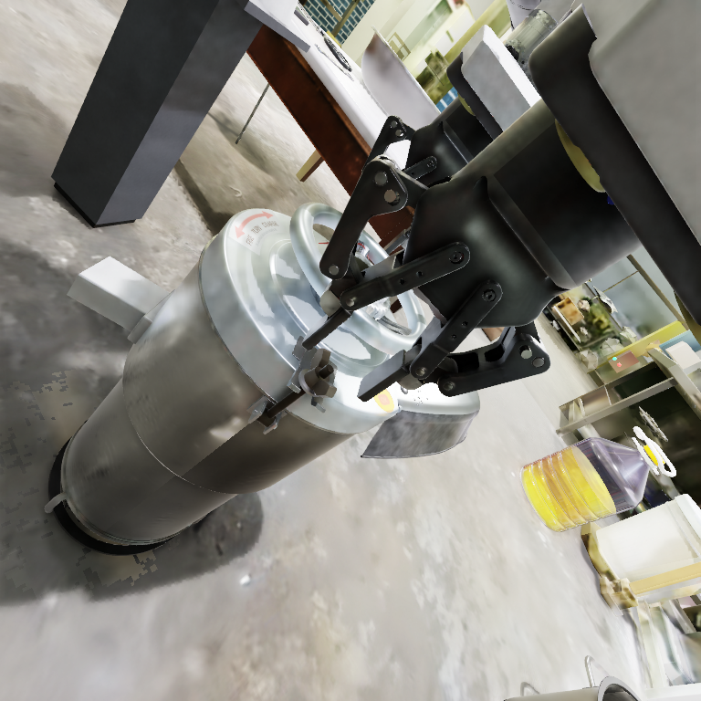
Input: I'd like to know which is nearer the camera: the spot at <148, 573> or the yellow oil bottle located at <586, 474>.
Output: It's the spot at <148, 573>.
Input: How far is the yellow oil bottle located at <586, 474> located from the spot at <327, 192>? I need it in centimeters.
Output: Somewhere around 164.3 centimetres.
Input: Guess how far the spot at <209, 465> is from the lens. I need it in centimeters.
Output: Close to 33.1 centimetres.
